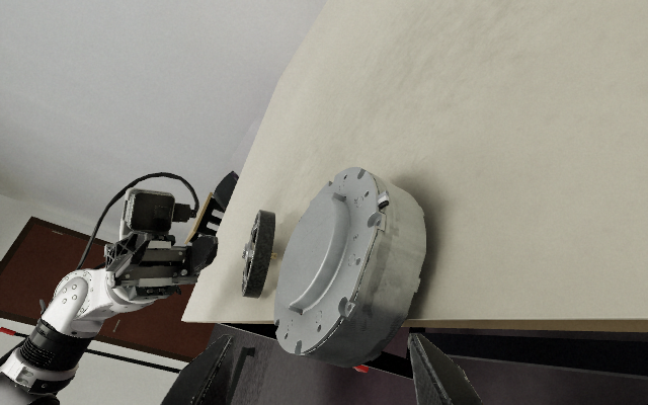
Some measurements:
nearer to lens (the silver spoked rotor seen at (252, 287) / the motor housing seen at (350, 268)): The motor housing.
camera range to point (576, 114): 11.4 cm.
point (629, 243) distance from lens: 8.6 cm.
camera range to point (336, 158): 30.8 cm.
